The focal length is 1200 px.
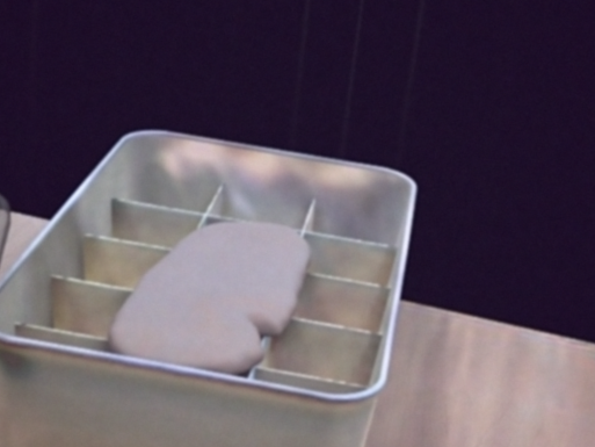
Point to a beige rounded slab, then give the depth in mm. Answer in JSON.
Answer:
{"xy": [219, 282], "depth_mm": 665}

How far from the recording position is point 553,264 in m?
1.832

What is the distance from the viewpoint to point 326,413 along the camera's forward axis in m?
0.545

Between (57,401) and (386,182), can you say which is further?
(386,182)

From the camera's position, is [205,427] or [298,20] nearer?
[205,427]

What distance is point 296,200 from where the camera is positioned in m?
0.817

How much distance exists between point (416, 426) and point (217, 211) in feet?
0.729

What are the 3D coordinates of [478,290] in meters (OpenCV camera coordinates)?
(0.289, 0.108, 1.915)

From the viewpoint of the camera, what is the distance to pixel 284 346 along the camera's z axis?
66.5 centimetres

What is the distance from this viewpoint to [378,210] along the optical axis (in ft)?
2.658

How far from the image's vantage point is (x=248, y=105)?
2046 mm

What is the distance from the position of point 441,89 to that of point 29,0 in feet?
2.532

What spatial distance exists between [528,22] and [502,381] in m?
1.095

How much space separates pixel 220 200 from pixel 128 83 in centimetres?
132.3

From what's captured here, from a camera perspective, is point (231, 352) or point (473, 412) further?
point (473, 412)

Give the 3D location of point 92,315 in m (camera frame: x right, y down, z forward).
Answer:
(-0.116, 0.052, 0.675)

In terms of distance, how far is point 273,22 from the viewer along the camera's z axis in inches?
78.44

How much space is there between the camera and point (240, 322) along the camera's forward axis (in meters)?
0.621
